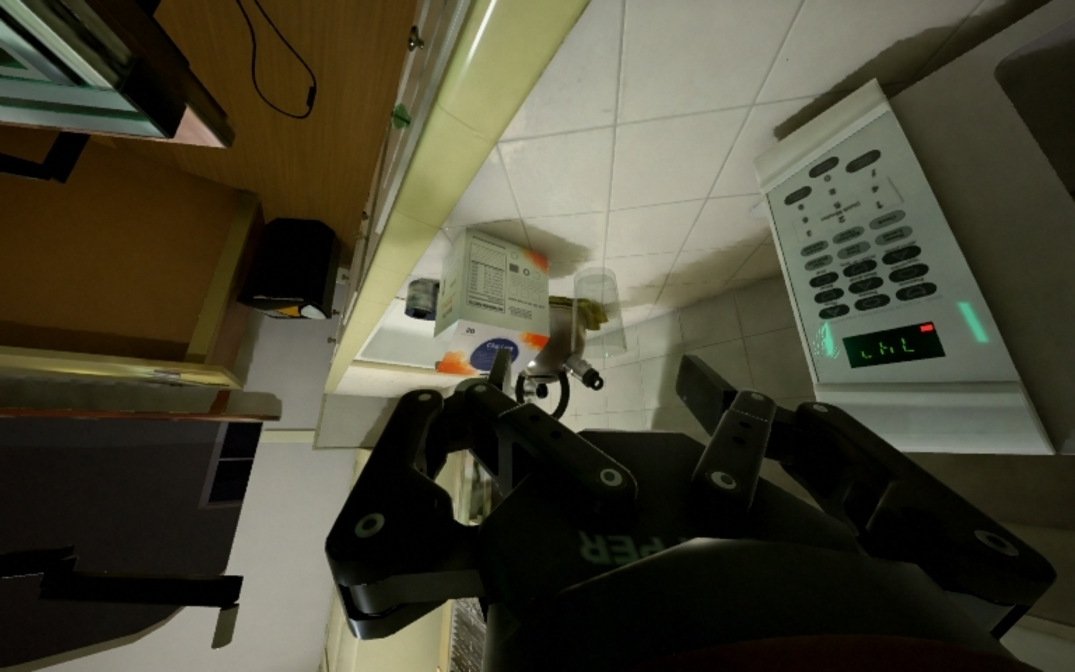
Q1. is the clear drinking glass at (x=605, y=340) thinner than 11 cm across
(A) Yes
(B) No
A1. (A) Yes

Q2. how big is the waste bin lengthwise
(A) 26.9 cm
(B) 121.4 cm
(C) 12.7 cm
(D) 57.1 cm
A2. (D) 57.1 cm

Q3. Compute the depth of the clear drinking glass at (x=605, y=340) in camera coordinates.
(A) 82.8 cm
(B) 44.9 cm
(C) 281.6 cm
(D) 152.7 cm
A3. (B) 44.9 cm

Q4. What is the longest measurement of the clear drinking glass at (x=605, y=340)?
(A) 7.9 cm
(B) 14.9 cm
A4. (B) 14.9 cm

